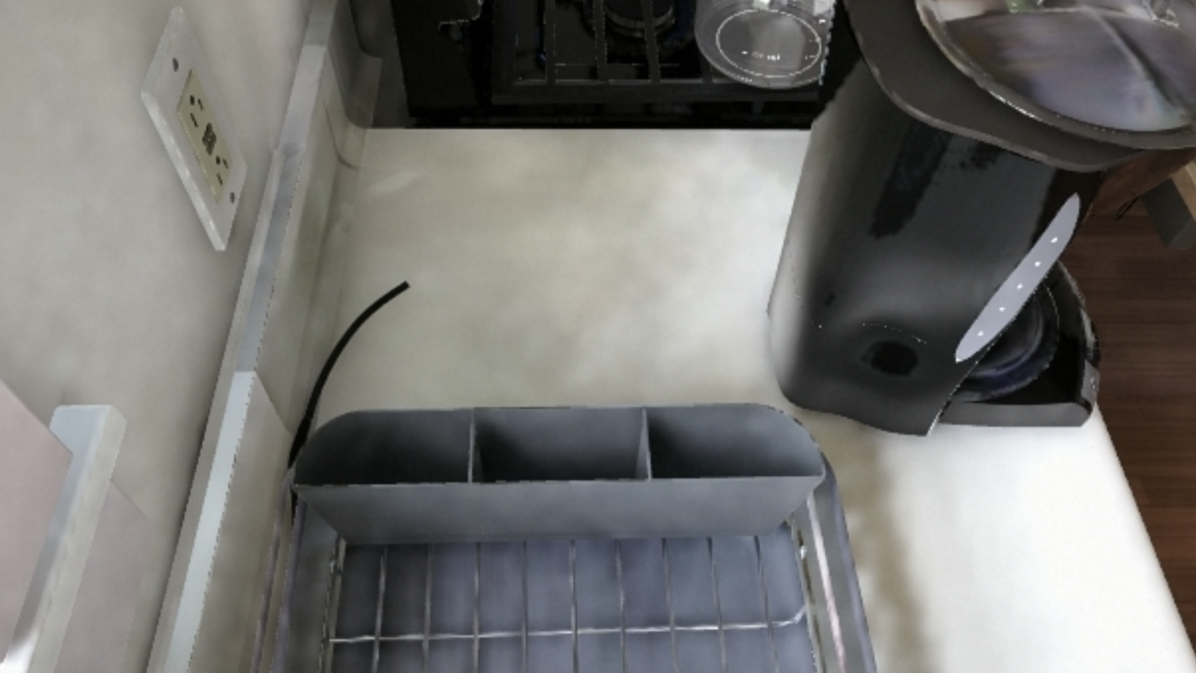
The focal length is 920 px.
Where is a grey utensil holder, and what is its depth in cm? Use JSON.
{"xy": [550, 487], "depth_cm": 51.0}
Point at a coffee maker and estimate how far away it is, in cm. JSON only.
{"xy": [905, 163], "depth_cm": 49.2}
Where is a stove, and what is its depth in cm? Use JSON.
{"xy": [542, 92], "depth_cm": 87.3}
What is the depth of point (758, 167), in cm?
86.3
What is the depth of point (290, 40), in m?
0.767
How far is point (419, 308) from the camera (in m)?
0.762
